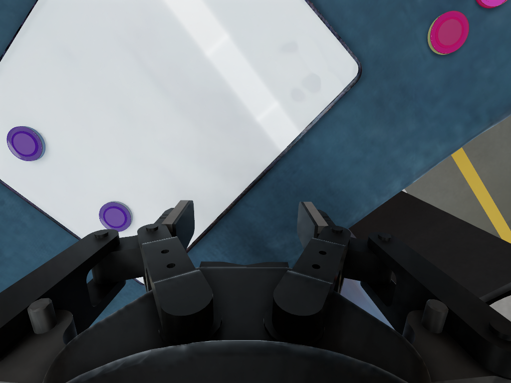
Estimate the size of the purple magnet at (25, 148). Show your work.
True span ≈ 3.1 cm
Edge pixels: (25, 126), (25, 161)
Span in pixels = 161 − 126 = 35 px
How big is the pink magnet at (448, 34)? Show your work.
True span ≈ 3.0 cm
Edge pixels: (440, 16), (456, 49)
Span in pixels = √((456 − 440)² + (49 − 16)²) = 37 px
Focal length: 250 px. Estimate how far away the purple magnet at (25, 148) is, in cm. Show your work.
Distance from the camera = focal length × true span ÷ span in pixels = 250 × 3.1 ÷ 35 = 22.1 cm
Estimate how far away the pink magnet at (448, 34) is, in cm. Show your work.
Distance from the camera = focal length × true span ÷ span in pixels = 250 × 3.0 ÷ 37 = 20.3 cm
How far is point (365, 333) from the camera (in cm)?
6.1
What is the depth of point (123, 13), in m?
0.200
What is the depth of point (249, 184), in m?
0.240
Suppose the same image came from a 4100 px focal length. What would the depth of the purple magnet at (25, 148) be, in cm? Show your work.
Distance from the camera = focal length × true span ÷ span in pixels = 4100 × 3.1 ÷ 35 = 363.1 cm
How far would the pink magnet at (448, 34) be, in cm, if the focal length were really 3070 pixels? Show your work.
Distance from the camera = focal length × true span ÷ span in pixels = 3070 × 3.0 ÷ 37 = 248.9 cm
